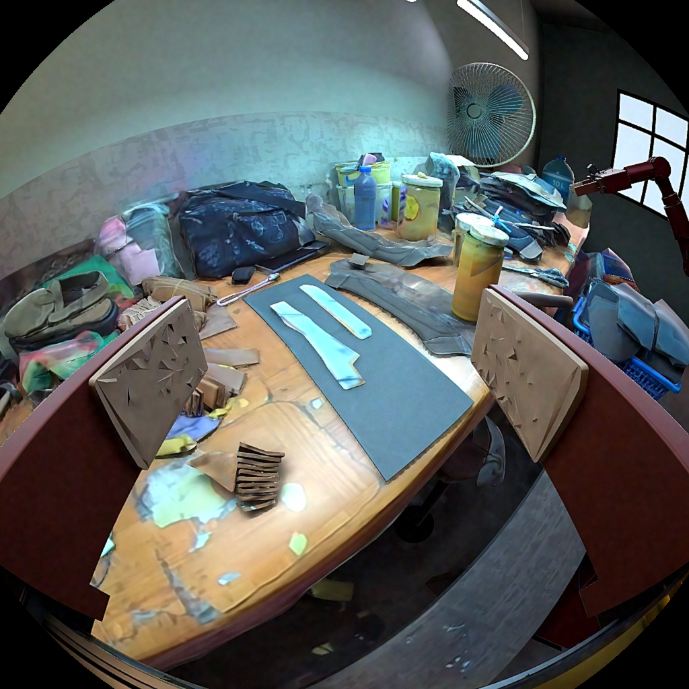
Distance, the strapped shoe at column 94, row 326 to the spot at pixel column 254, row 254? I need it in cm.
35.1 centimetres

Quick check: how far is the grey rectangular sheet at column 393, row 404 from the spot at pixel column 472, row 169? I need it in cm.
129.7 centimetres

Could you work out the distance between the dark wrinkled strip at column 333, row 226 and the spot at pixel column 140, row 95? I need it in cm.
57.7 centimetres

